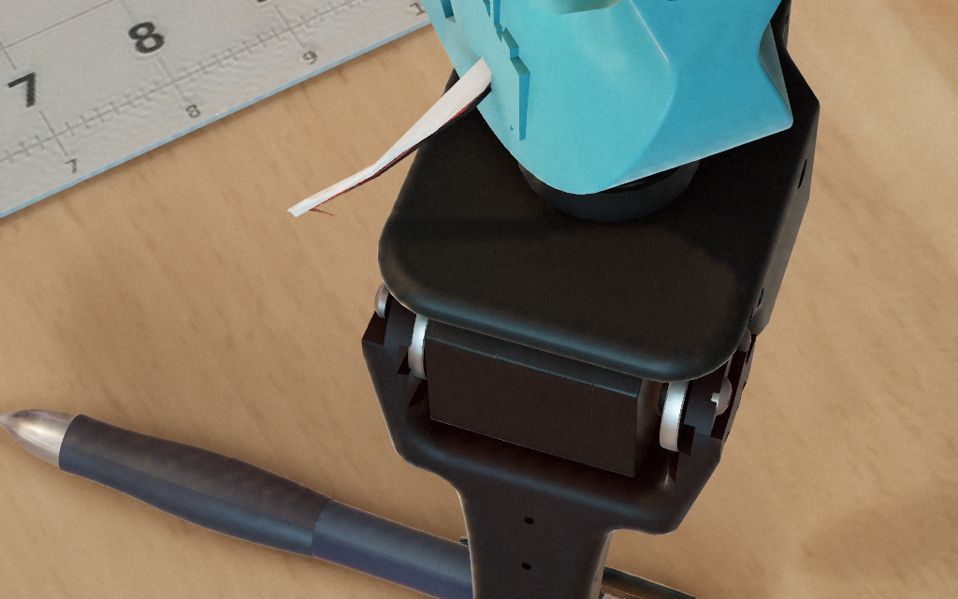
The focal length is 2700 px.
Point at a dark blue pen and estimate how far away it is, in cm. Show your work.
Pixel: (334, 531)
Edges: (226, 535), (250, 463)
Span in the image = √((250 - 226)² + (535 - 463)²) = 76 px
True span ≈ 1.3 cm
Distance from the camera = focal length · true span / span in the image = 2700 · 1.3 / 76 = 46.2 cm
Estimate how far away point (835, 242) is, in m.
0.496
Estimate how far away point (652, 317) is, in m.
0.332
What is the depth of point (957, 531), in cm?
46.2
